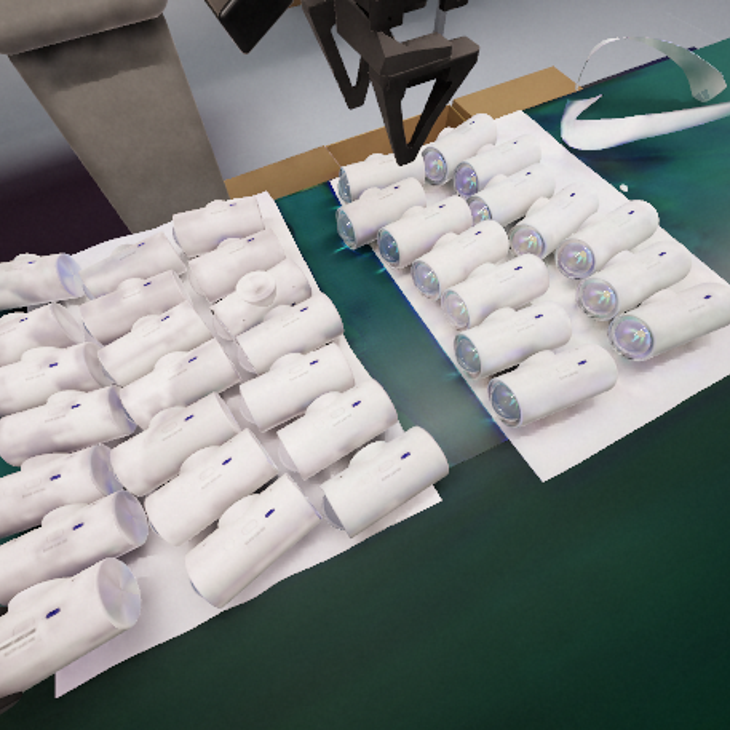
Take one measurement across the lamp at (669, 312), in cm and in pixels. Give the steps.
True size ≈ 5.4 cm
Opposite edges: (661, 291), (683, 343)
Size in the image = √((683 - 661)² + (343 - 291)²) = 56 px
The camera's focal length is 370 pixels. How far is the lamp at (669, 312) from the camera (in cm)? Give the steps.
Depth = focal length × true size / size in the image = 370 × 5.4 / 56 = 35.7 cm
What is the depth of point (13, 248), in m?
1.506
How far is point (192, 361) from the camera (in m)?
0.332
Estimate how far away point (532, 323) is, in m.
0.335
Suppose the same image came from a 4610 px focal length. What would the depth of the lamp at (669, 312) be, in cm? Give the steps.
Depth = focal length × true size / size in the image = 4610 × 5.4 / 56 = 444.5 cm
